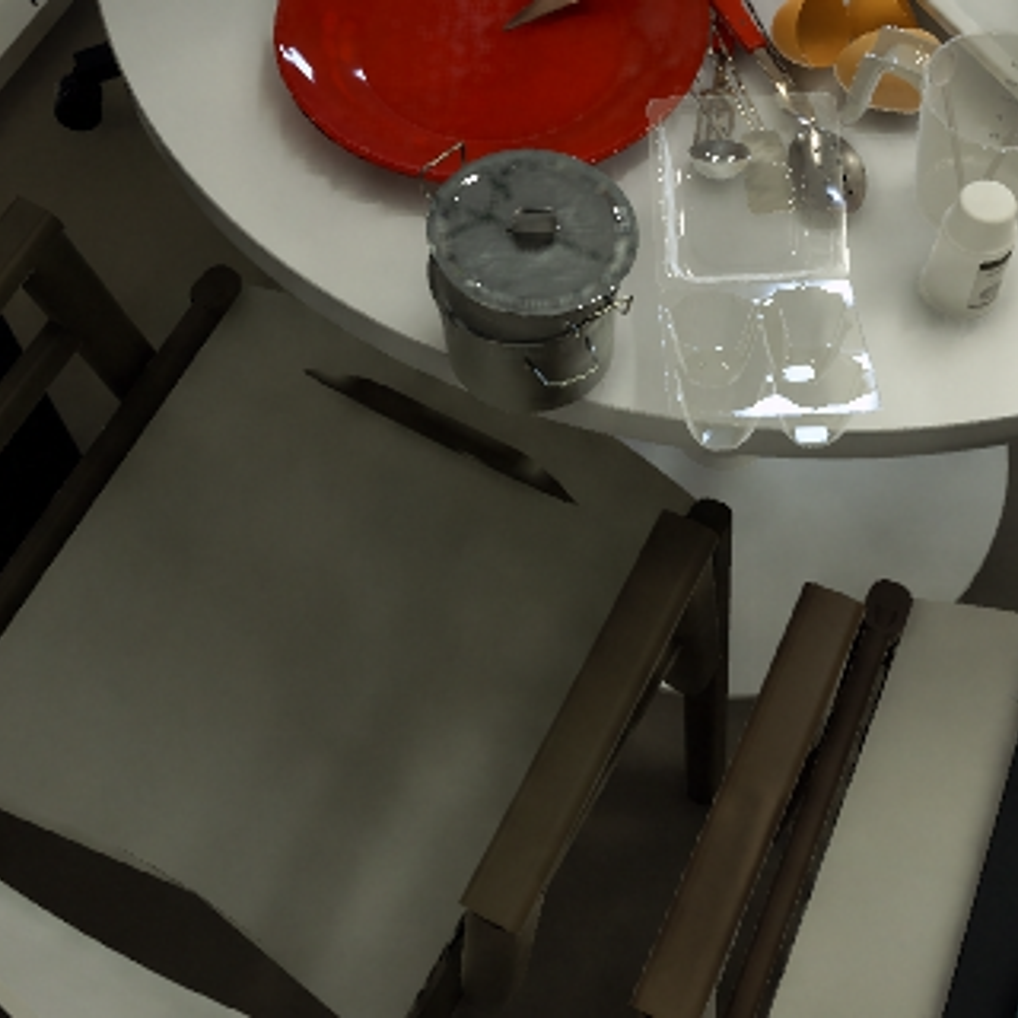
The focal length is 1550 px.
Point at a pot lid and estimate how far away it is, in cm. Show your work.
Position in the image: (475, 237)
Edges: (427, 232), (638, 232)
Apparent size = 638 - 427 = 211 px
Real size ~ 10.1 cm
Distance = focal length * real size / apparent size = 1550 * 10.1 / 211 = 74.2 cm
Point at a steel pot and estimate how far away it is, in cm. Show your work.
Position in the image: (561, 370)
Edges: (442, 325), (604, 372)
Apparent size = sqrt((604 - 442)**2 + (372 - 325)**2) = 169 px
Real size ~ 8.9 cm
Distance = focal length * real size / apparent size = 1550 * 8.9 / 169 = 81.6 cm
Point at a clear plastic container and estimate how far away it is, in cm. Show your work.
Position in the image: (723, 208)
Edges: (655, 279), (848, 261)
Apparent size = sqrt((848 - 655)**2 + (279 - 261)**2) = 194 px
Real size ~ 10.1 cm
Distance = focal length * real size / apparent size = 1550 * 10.1 / 194 = 80.7 cm
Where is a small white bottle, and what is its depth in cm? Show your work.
Position in the image: (978, 214)
Edges: (935, 240), (1008, 259)
Apparent size = sqrt((1008 - 935)**2 + (259 - 240)**2) = 75 px
Real size ~ 3.8 cm
Distance = focal length * real size / apparent size = 1550 * 3.8 / 75 = 78.5 cm
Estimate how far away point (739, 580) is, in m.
1.55
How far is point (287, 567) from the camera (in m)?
1.15
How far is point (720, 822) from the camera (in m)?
0.83
